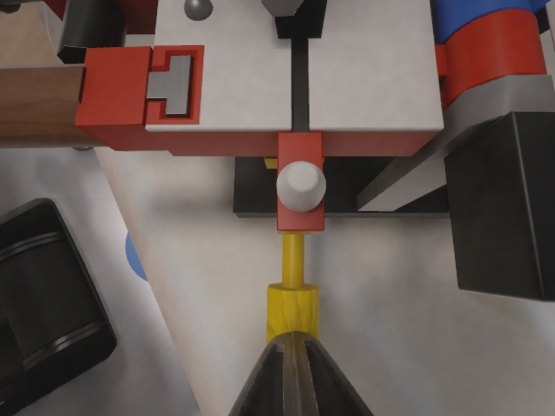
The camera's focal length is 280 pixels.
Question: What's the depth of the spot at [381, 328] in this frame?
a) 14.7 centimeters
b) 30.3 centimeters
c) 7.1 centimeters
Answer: a

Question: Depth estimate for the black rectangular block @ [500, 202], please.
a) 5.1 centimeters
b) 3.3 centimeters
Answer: a

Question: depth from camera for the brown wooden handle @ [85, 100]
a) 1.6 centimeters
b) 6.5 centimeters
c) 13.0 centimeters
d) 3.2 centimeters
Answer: b

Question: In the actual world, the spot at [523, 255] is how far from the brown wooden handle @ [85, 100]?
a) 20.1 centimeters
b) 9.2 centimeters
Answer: b

